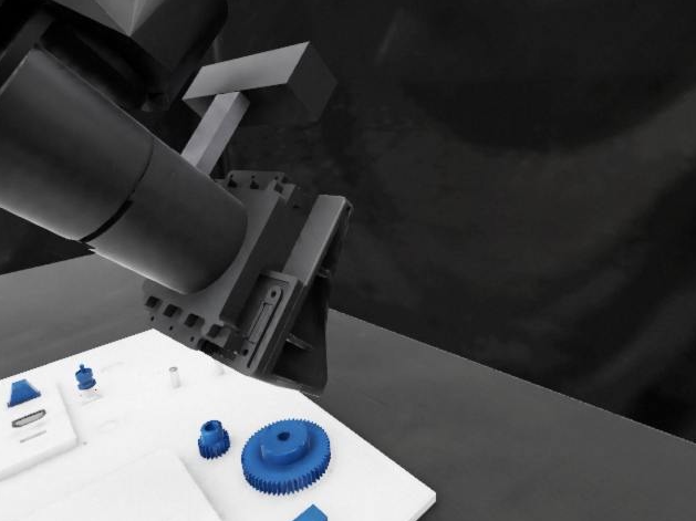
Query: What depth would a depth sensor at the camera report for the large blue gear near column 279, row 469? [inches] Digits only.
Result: 10.8
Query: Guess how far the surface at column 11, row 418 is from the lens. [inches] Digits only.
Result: 13.5
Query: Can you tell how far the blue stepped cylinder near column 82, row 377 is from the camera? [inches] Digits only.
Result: 14.5
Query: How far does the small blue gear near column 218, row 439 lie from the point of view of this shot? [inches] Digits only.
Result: 11.9
